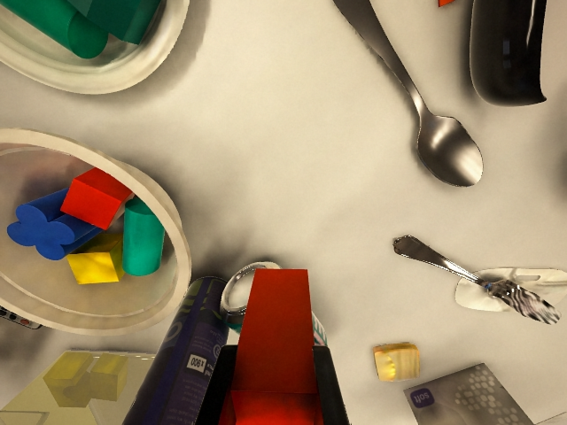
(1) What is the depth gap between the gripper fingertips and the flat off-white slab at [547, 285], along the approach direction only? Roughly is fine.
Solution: 6 inches
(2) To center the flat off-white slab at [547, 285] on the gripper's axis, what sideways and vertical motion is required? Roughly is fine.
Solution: Right by 12 inches and down by 2 inches
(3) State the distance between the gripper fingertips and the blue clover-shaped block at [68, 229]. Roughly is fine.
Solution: 6 inches
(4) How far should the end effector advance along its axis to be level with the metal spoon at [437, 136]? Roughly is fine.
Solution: 4 inches
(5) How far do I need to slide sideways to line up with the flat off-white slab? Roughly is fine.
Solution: Right by 12 inches
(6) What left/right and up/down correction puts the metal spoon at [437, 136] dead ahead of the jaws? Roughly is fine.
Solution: Right by 5 inches and up by 4 inches
